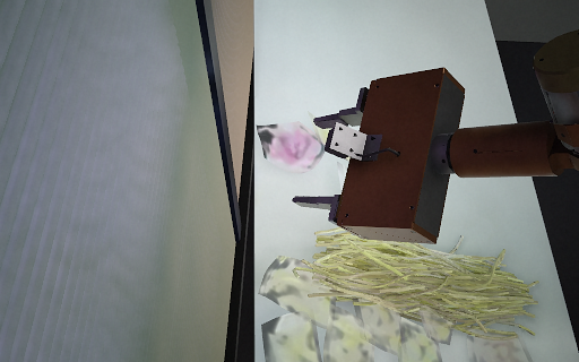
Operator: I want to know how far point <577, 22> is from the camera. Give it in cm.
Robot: 216.8 cm.
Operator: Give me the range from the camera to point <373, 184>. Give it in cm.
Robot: 52.7 cm.
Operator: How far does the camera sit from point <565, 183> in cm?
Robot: 182.8 cm.
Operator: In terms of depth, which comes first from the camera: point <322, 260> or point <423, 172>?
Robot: Point <423, 172>.
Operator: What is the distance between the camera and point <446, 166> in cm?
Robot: 49.8 cm.
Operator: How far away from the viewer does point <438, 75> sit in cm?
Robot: 52.6 cm.
